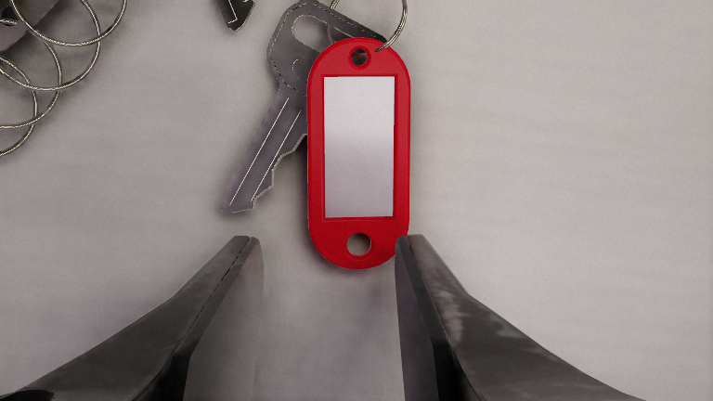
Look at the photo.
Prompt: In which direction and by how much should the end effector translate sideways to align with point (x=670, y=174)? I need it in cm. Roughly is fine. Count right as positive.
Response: +8

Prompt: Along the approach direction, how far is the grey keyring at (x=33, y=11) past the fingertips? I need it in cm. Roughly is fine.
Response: 4

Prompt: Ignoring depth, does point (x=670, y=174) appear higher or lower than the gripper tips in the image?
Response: higher

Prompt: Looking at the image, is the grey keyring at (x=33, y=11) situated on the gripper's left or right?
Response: left

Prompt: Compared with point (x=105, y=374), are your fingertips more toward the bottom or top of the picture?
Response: top

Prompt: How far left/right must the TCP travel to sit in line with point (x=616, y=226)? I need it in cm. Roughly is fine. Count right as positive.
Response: +6

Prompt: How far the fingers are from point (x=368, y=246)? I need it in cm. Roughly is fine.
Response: 2

